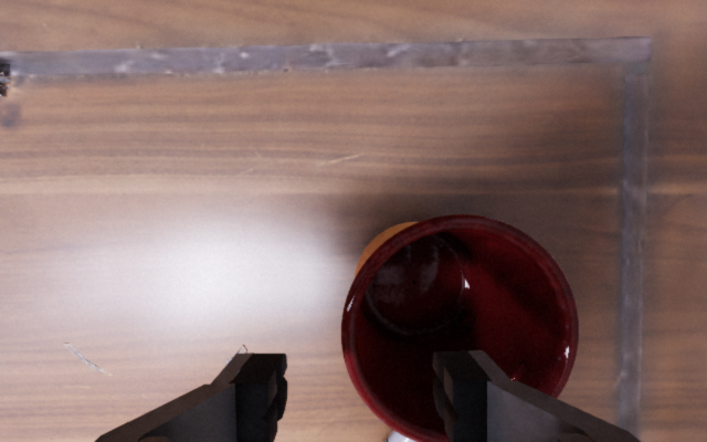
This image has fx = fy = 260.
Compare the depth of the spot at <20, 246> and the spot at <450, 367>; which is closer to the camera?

The spot at <450, 367>.

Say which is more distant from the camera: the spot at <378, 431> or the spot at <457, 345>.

The spot at <378, 431>.

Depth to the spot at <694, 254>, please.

~18.1cm.

